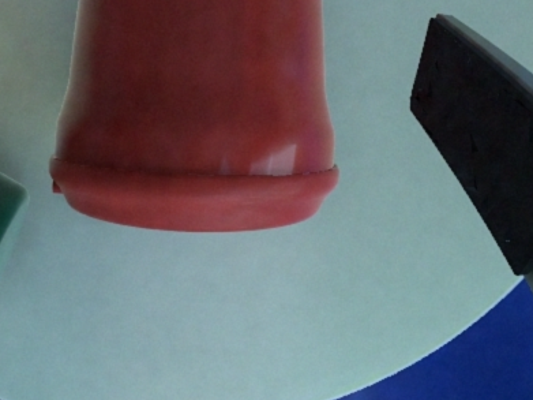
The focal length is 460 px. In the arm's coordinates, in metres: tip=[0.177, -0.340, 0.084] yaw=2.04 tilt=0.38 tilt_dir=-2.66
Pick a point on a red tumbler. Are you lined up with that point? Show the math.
Red tumbler: pixel (217, 14)
Spot straight below the gripper: (198, 52)
Gap right in the image ≈ 0.004 m
Gap up in the image ≈ 0.008 m
Image right, in the arm's axes = (cos(yaw), sin(yaw)) = (cos(2.04), sin(2.04)) = (-0.452, 0.892)
Image up, in the arm's axes = (-sin(yaw), cos(yaw)) = (-0.892, -0.452)
Move = gap right × image right + gap up × image up = 0.004 × (-0.452, 0.892) + 0.008 × (-0.892, -0.452) = (-0.009, 0.000) m
Goal = tip + move = (0.177, -0.340) + (-0.009, 0.000) = (0.168, -0.340) m
Distance to move = √((-0.009)² + 0.000²) = 0.009 m
Lined up (within 0.02 m)? 0.009 < 0.02, so yes
